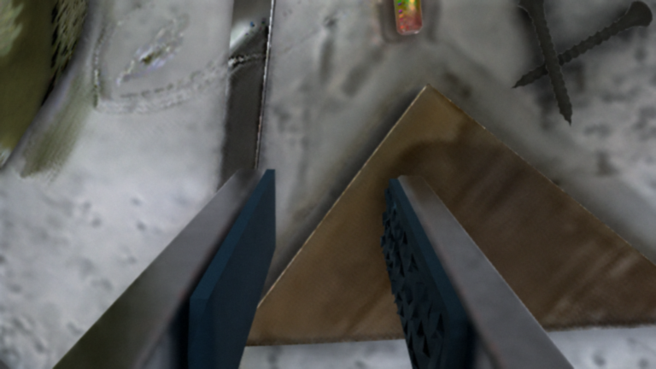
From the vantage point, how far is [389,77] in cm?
12.5

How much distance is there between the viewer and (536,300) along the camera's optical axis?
0.362 feet

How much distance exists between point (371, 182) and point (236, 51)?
6.0 cm

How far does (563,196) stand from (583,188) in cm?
2.3

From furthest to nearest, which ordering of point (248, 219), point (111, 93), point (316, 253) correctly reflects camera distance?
point (111, 93) → point (316, 253) → point (248, 219)

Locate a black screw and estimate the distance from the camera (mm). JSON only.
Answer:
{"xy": [543, 32], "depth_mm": 112}

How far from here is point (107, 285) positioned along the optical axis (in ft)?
0.477

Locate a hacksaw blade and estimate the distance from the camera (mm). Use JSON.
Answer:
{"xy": [240, 137], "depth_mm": 130}

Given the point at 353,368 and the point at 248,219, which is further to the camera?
the point at 353,368

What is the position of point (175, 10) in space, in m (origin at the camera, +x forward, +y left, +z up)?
(0.130, 0.049, 0.056)

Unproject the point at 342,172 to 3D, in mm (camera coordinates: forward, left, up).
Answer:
(130, -5, 4)

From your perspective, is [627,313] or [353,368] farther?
[353,368]

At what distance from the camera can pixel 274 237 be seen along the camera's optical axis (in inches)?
3.81

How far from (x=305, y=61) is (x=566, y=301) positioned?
10.2 centimetres

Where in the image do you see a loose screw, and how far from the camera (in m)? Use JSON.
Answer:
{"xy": [638, 17], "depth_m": 0.109}

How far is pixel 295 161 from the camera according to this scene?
0.132m

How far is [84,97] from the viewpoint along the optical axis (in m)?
0.137

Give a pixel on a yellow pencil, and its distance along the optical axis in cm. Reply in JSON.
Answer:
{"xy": [404, 10], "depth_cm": 11.5}

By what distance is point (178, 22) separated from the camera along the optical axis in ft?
0.427

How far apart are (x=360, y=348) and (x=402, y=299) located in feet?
0.246

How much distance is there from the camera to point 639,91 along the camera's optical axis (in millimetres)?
117
